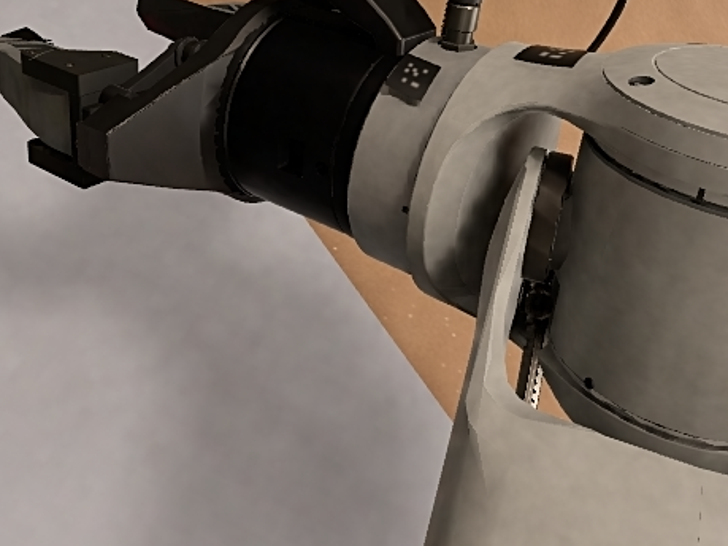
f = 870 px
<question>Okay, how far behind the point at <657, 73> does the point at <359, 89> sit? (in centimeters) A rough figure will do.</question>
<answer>4</answer>
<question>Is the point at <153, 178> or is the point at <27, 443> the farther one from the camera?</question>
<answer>point at <27, 443></answer>
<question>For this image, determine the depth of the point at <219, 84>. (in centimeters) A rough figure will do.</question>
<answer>27</answer>
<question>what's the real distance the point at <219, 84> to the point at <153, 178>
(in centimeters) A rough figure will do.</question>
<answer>4</answer>
